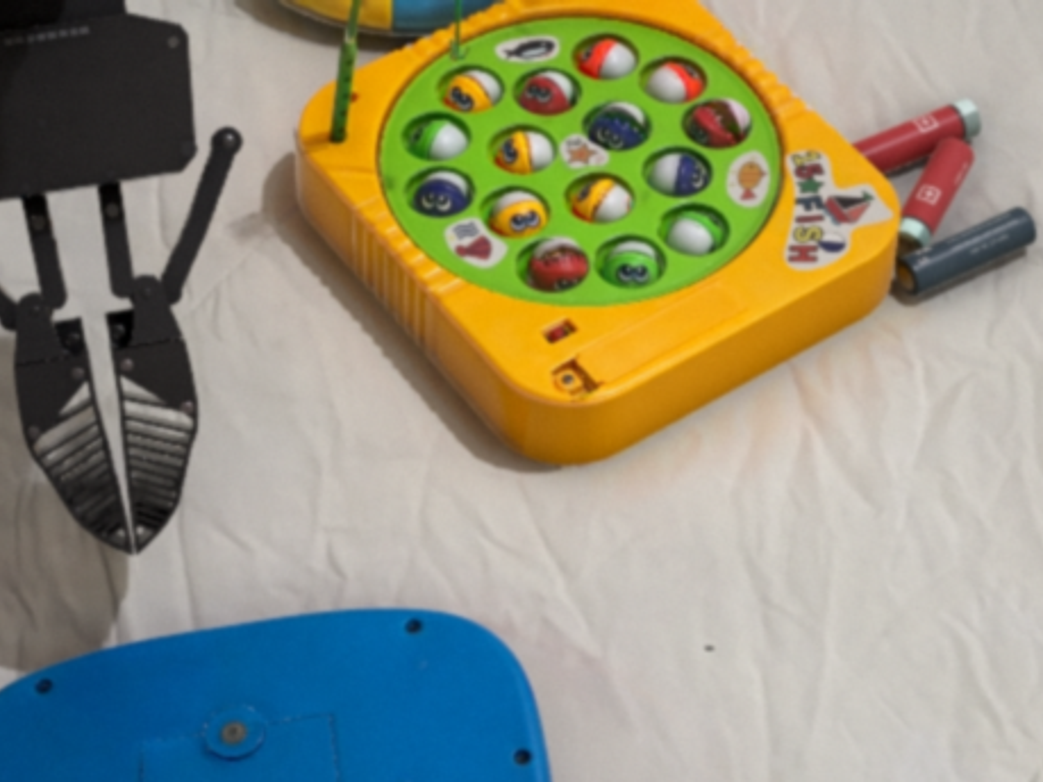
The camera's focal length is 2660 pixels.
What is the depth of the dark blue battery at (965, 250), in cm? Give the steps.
Actual size ≈ 5.1 cm
Opposite edges: (897, 281), (1033, 221)
Size in the image = √((1033 - 897)² + (281 - 221)²) = 149 px
Distance = focal length · actual size / size in the image = 2660 · 5.1 / 149 = 91.0 cm
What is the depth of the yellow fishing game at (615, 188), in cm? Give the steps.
Actual size ≈ 16.2 cm
Opposite edges: (390, 313), (792, 91)
Size in the image = √((792 - 390)² + (313 - 91)²) = 459 px
Distance = focal length · actual size / size in the image = 2660 · 16.2 / 459 = 93.9 cm
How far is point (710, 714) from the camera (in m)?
0.808
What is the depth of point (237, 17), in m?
0.996
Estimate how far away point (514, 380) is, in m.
0.847
